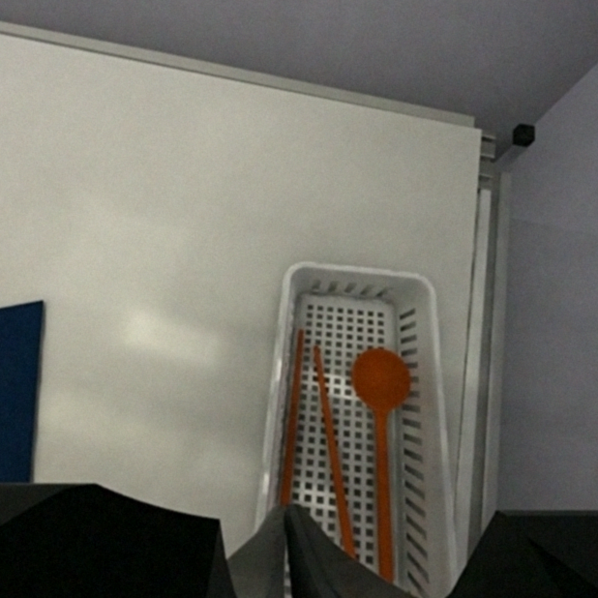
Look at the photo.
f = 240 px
Query: What depth would a depth sensor at the camera report for pixel (326, 400)? In millimetres, please.
Result: 183
Query: Determine whether pixel (174, 417) is positioned farther from the camera than pixel (197, 184). True or false?
Result: false
Query: Camera distance of the orange spoon @ (388, 372)? In millimetres, please.
Result: 197
Query: From the camera, how far is pixel (194, 381)? In millimetres, please.
Result: 188
